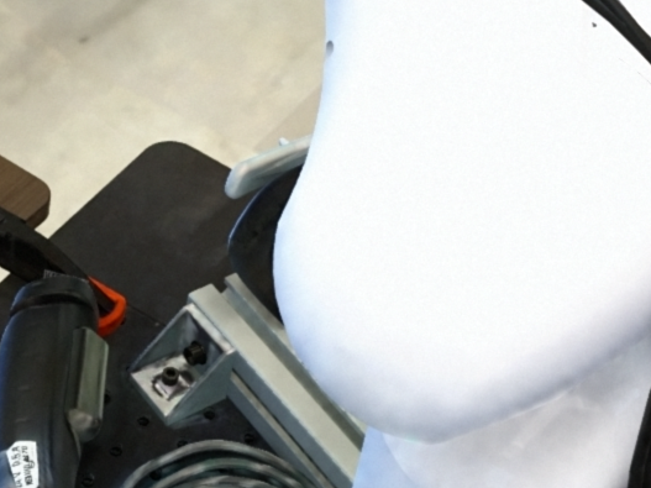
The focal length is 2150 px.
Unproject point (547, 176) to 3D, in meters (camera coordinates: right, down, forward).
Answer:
(0.069, -0.021, 0.673)

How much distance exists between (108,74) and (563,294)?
6.157 ft

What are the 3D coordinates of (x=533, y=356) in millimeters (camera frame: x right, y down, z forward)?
(64, 35, 676)

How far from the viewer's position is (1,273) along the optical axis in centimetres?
226.4

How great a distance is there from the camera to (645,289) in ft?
2.298

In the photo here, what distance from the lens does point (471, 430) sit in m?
0.692

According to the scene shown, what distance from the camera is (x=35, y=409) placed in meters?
1.071

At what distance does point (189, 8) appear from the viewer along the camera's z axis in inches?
103.09

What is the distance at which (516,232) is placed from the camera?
0.667 m

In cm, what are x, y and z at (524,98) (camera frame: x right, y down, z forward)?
(6.2, -4.5, 67.3)

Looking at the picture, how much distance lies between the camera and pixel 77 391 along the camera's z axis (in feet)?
3.559

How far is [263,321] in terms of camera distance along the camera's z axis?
1.149 m

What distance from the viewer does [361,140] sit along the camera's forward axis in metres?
0.682
